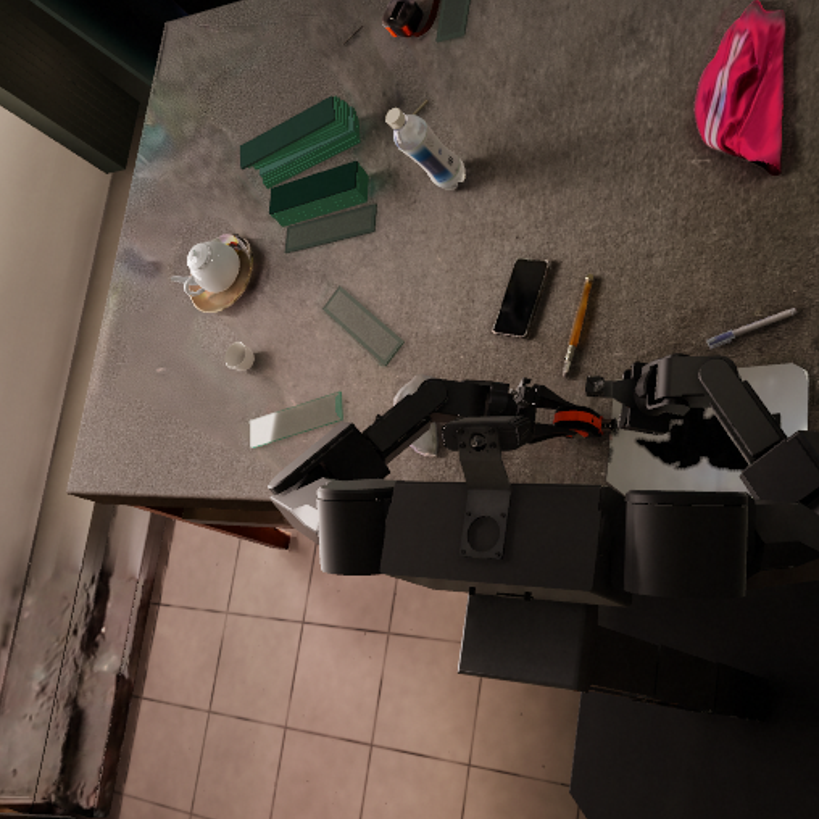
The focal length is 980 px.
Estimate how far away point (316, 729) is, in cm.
272.4
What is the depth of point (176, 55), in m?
2.486
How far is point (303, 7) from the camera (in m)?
2.262
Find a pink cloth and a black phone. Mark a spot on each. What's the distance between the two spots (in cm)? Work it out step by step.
Pink cloth: at (752, 99), depth ~ 158.8 cm
Black phone: at (519, 324), depth ~ 174.1 cm
Difference in the image plane ~ 48.9 cm
Depth difference = 174.1 - 158.8 = 15.3 cm
Straight-line distance = sqrt(difference in the image plane**2 + depth difference**2) = sqrt(48.9**2 + 15.3**2) = 51.2 cm
